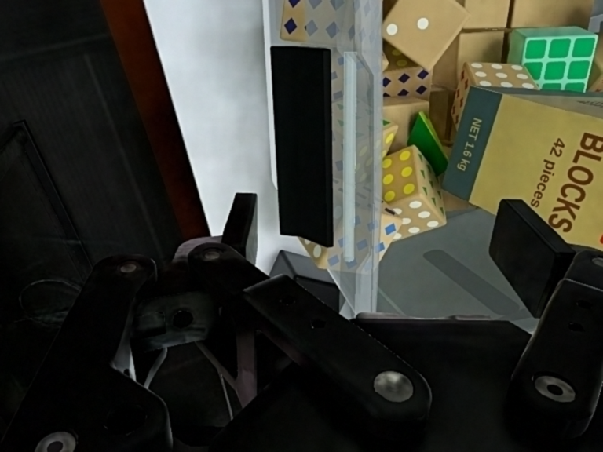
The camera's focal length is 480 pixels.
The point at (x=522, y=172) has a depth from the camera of 13.2 inches.
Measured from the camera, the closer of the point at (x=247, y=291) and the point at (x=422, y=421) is the point at (x=422, y=421).
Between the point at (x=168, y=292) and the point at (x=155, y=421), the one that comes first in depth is the point at (x=155, y=421).
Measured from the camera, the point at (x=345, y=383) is 3.0 inches away.
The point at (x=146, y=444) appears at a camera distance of 2.7 inches.
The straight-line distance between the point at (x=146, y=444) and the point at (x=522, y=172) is 12.9 inches.
